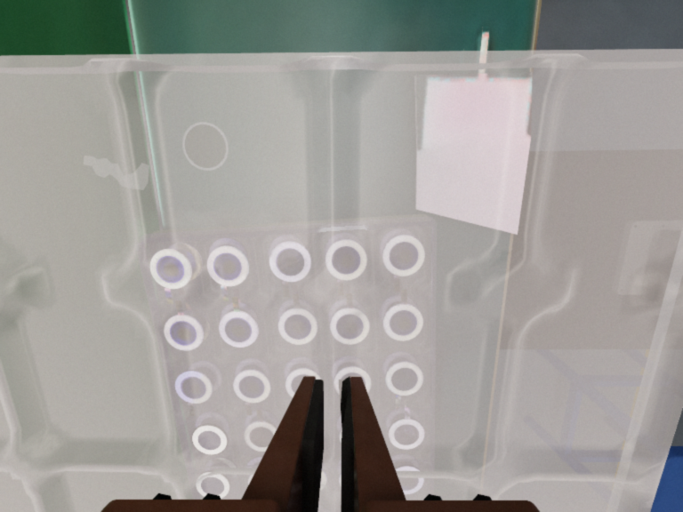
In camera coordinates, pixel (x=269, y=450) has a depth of 6.5 centimeters.
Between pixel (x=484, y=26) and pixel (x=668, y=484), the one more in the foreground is pixel (x=484, y=26).
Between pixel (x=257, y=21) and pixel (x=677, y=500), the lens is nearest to pixel (x=257, y=21).
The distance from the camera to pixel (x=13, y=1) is 27.5 centimeters.
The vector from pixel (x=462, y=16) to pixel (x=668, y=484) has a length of 113.3 centimeters.
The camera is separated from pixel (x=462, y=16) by 27.1 centimeters.
